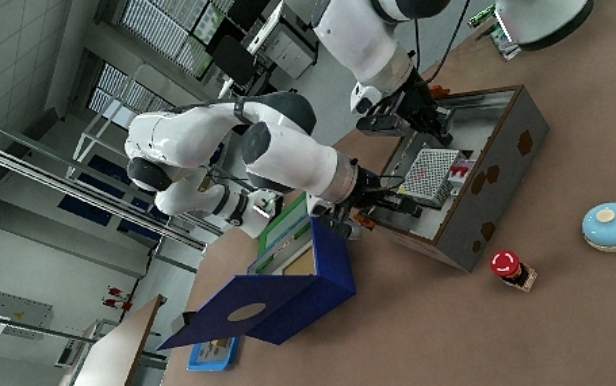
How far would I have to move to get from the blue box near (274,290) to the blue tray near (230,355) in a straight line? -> 51.6 centimetres
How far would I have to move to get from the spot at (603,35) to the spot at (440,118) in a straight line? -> 33.8 centimetres
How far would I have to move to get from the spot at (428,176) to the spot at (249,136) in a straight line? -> 35.8 centimetres
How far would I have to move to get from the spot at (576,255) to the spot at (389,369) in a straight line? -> 36.1 centimetres
